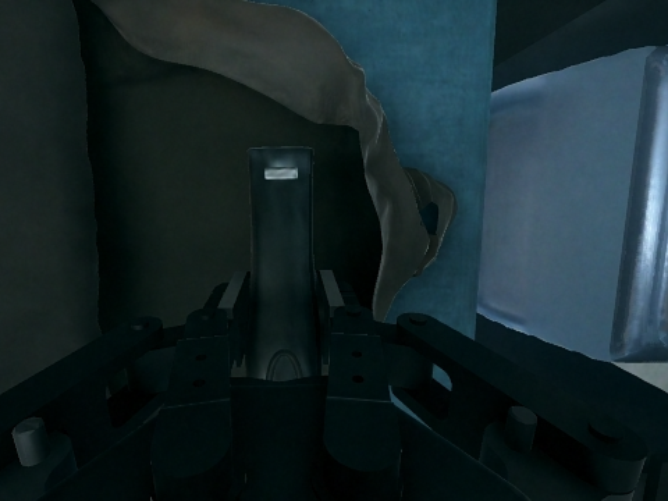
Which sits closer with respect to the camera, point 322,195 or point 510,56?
point 322,195

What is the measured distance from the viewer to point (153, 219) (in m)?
0.223

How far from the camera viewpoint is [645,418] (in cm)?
37.8

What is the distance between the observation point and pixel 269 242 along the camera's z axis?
0.133 m

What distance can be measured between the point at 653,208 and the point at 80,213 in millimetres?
399

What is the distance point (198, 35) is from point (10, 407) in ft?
0.585

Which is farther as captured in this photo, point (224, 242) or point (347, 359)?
point (224, 242)

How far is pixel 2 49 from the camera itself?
0.141 meters

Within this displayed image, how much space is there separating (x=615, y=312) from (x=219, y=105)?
35.8cm

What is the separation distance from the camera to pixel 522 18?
0.440m

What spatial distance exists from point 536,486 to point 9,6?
23.6 centimetres

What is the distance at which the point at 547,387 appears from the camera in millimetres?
87

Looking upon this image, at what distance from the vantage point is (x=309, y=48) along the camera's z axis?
174 mm

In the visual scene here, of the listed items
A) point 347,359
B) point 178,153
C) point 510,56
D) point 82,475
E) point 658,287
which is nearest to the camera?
point 82,475

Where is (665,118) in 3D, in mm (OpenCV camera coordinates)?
(246, -99, 309)

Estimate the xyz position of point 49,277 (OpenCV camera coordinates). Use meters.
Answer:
(-0.127, 0.012, 0.154)

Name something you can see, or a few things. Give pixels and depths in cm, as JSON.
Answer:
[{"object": "black stapler", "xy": [274, 189], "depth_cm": 13.5}]

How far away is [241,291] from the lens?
13.0 centimetres
